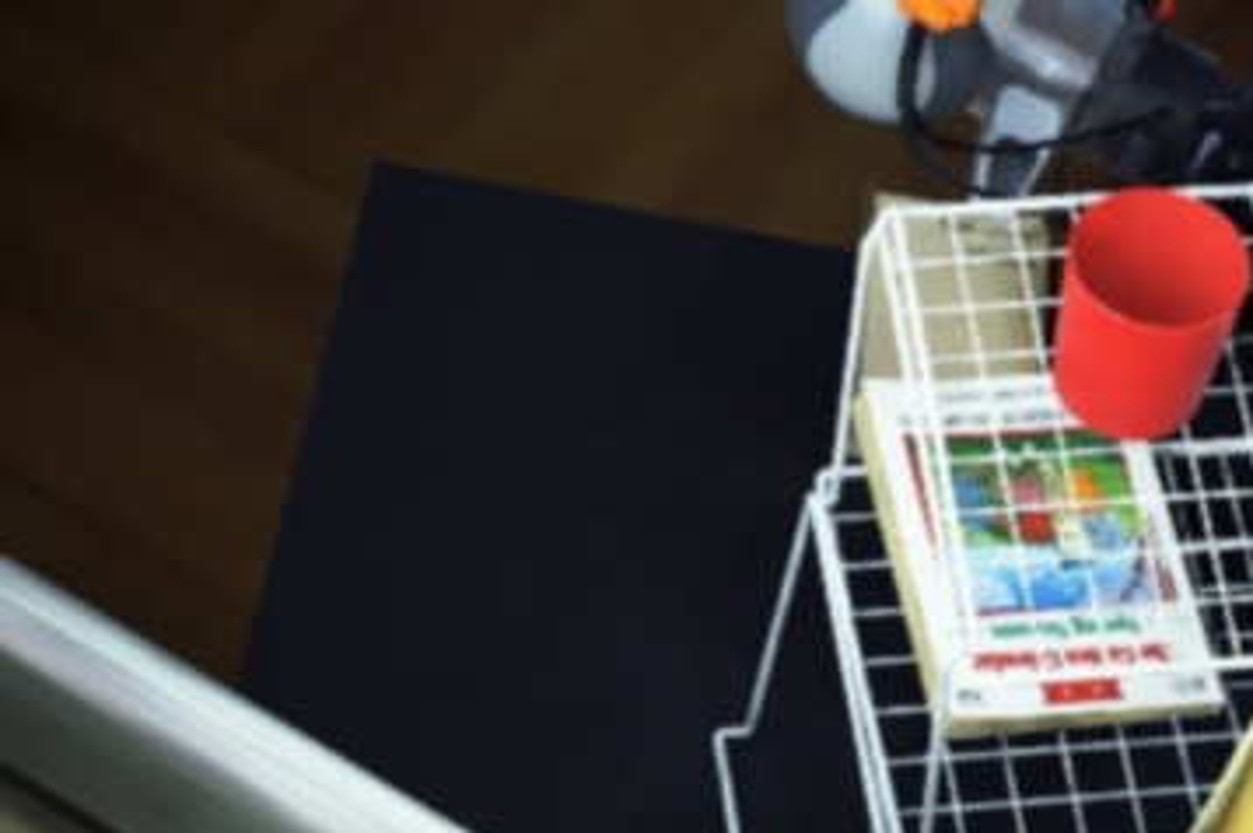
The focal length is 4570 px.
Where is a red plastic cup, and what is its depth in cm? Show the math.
Pixel: (1121, 267)
Endpoints: (1115, 436), (1176, 193)
Size in pixels = sqrt((1176 - 1115)^2 + (436 - 193)^2) = 251 px
Physical size: about 10.4 cm
Distance from the camera = focal length * physical size / size in pixels = 4570 * 10.4 / 251 = 189.4 cm
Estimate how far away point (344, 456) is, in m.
2.322
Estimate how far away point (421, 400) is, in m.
2.351
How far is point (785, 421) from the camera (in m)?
2.379
